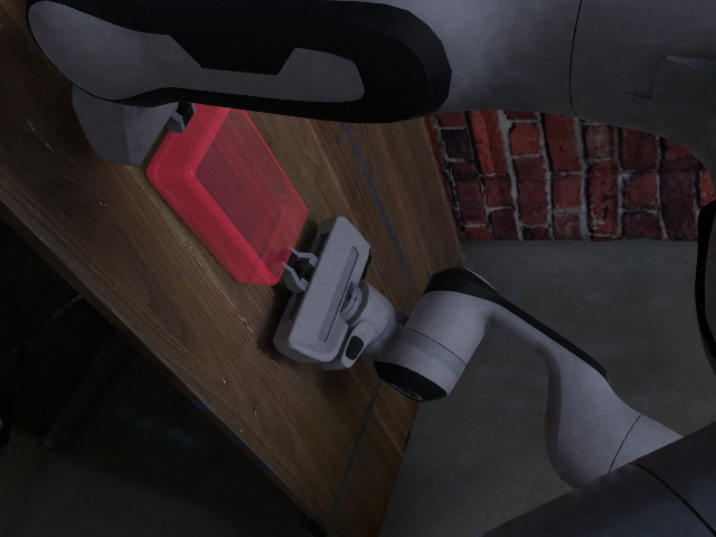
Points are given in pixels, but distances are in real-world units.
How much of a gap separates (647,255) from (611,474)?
1397 millimetres

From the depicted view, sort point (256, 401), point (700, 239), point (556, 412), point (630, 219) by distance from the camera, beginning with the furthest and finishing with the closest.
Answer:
point (630, 219) → point (256, 401) → point (556, 412) → point (700, 239)

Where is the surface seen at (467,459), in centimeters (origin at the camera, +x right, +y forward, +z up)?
(21.6, 126.8, -37.7)

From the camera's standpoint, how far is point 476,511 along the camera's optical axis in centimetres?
120.0

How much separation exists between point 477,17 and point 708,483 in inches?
7.73

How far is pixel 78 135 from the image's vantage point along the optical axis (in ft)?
1.819

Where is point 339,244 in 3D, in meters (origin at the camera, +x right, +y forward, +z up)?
(-0.024, 0.848, 0.032)

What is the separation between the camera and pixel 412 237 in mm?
1260

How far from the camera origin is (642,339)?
1.316 meters

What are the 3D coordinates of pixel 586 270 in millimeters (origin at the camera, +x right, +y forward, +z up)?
(521, 1462, -4)

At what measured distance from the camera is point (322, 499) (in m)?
1.010

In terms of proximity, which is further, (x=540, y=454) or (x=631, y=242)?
(x=631, y=242)

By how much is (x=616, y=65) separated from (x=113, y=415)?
1594 mm

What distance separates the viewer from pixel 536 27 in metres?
0.260

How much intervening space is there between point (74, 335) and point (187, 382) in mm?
1049

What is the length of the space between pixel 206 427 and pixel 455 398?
1.925 feet

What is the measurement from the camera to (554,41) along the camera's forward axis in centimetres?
26.1

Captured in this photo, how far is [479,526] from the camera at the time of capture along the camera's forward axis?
3.877 feet

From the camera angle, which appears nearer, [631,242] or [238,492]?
[238,492]

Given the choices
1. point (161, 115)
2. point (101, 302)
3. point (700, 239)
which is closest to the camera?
point (700, 239)

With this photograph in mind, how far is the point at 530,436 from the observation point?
1.258 m

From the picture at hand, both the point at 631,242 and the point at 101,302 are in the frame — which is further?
the point at 631,242

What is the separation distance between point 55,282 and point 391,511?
0.958 metres
